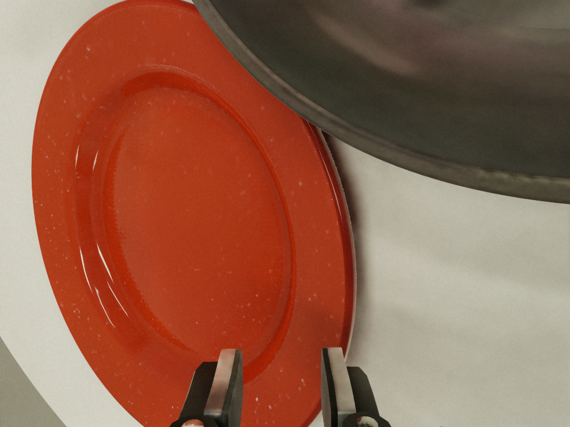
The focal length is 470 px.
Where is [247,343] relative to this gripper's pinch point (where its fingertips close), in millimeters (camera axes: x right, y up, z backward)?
(-20, -22, -111)

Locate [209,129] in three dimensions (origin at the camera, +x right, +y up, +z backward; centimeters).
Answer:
(-4.1, 4.5, -25.5)

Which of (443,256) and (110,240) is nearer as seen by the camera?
(443,256)

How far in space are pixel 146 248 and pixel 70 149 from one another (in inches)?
3.31

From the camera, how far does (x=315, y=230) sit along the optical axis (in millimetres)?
202

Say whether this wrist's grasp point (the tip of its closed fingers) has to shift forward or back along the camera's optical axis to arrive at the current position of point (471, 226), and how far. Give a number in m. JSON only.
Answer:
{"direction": "forward", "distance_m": 0.025}

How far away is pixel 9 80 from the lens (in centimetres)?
37.6

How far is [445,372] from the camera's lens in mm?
203

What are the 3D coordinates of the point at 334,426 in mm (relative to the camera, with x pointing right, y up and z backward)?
(13, -55, -121)

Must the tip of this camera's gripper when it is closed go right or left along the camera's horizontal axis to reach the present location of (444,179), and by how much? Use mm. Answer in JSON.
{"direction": "right", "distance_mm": 44}

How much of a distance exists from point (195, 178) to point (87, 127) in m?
0.093

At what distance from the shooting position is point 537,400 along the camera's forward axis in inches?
7.16

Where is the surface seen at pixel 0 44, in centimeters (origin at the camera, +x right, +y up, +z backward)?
(-22.4, 13.4, -37.3)

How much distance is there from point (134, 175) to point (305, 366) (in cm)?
16.1

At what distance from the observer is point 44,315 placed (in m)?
0.418

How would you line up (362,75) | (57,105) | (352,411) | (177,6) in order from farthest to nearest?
(57,105) → (177,6) → (362,75) → (352,411)

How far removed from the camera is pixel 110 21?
0.253 m

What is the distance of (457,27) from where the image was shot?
0.550ft

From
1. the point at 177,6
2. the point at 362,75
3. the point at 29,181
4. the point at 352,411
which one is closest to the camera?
the point at 352,411

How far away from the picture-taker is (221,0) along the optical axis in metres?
0.168

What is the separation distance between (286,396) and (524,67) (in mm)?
175

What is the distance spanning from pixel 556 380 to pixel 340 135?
125 mm

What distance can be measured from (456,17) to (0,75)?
0.364 meters

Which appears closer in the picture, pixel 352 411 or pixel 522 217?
pixel 352 411

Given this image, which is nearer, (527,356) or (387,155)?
(387,155)

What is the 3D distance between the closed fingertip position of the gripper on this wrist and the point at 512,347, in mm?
93

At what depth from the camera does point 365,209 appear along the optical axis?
0.210 m
